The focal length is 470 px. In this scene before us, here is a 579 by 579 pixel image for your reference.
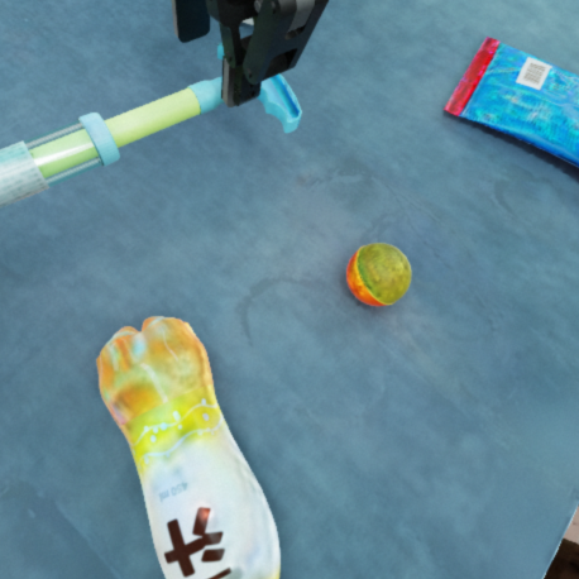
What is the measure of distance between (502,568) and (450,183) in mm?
301

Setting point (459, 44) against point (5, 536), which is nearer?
point (5, 536)

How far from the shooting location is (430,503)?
342 millimetres

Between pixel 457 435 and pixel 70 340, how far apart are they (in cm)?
29.0

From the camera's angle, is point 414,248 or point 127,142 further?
point 414,248

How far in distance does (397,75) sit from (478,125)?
3.76 inches

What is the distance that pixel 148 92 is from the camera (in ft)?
1.322

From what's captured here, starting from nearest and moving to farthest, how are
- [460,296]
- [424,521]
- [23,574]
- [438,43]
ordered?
[23,574]
[424,521]
[460,296]
[438,43]

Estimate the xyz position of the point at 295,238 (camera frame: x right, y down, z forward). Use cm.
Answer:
(0.5, -4.4, 38.5)

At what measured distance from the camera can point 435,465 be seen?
350 mm

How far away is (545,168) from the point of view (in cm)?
45.1

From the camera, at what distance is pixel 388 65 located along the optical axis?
459 millimetres

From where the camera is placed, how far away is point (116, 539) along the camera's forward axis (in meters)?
0.304

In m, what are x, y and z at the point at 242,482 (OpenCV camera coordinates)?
(-0.027, 0.108, 0.275)

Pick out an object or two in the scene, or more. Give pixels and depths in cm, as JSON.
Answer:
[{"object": "drink bottle", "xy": [177, 407], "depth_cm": 27.5}]

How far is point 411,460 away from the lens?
0.348 meters

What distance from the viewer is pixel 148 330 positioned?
0.930 ft

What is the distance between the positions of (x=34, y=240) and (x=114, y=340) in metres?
0.130
